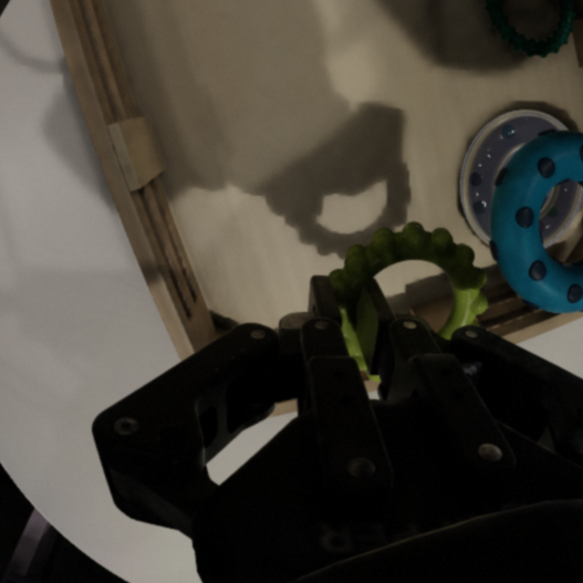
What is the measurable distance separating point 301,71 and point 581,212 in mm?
201

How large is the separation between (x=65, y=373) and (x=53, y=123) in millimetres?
168

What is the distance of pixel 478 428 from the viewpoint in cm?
8.0

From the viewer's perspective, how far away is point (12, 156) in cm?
20.8

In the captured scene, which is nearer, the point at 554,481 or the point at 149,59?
the point at 554,481

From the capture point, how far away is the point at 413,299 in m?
0.258

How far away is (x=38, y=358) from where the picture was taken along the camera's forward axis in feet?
0.877

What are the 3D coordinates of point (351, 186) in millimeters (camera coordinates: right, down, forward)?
(32, -56, 227)

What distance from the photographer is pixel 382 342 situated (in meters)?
0.137

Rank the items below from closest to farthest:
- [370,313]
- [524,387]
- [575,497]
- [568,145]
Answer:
1. [575,497]
2. [524,387]
3. [370,313]
4. [568,145]

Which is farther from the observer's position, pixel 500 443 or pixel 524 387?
pixel 524 387

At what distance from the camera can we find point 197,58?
0.633ft

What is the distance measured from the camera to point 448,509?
0.229ft

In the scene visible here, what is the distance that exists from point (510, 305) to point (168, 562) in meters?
0.399

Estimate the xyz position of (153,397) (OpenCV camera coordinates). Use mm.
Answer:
(-30, 24, 91)

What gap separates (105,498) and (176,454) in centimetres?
32.9

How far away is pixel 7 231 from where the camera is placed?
22.7 centimetres
